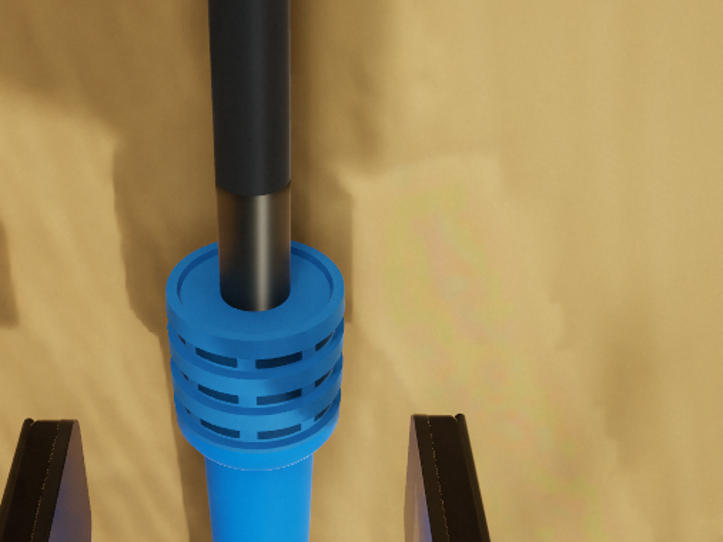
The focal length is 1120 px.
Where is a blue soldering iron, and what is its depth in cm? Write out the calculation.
Position in the image: (264, 437)
Edges: (165, 305), (345, 305)
Size in the image = 345 - 165 = 180 px
Physical size ~ 2.3 cm
Distance from the camera = focal length * physical size / size in the image = 1120 * 2.3 / 180 = 14.3 cm
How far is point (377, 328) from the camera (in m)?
0.168
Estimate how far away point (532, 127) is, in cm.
15.0
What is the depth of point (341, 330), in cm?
15.0
